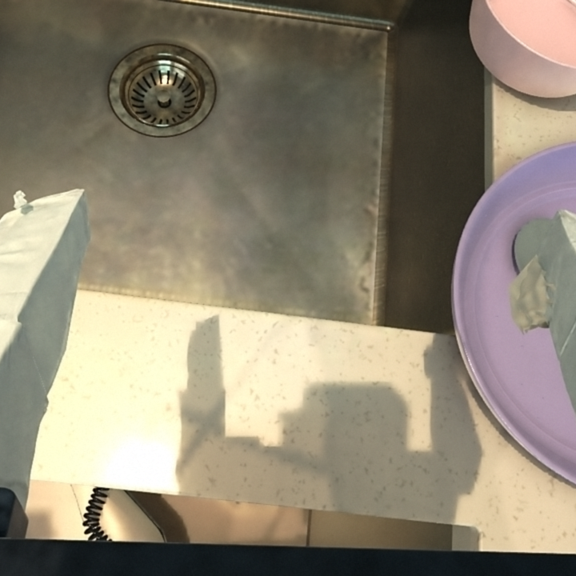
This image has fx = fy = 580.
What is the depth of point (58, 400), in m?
0.299
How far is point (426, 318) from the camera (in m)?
0.430
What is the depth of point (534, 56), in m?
0.319
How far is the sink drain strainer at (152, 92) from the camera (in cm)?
60.3
